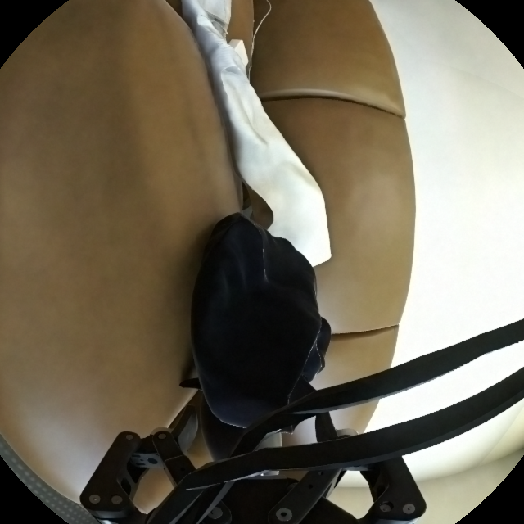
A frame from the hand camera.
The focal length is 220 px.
the white cloth seen at (292,201) L-R distance from jaws	57 mm to the right
fingertip offset to the spot at (181,68)	76 mm to the left, 298 mm up and 10 mm forward
finger-to-spot at (333,200) gap	406 mm
the spot at (354,328) from gripper fingertips	428 mm
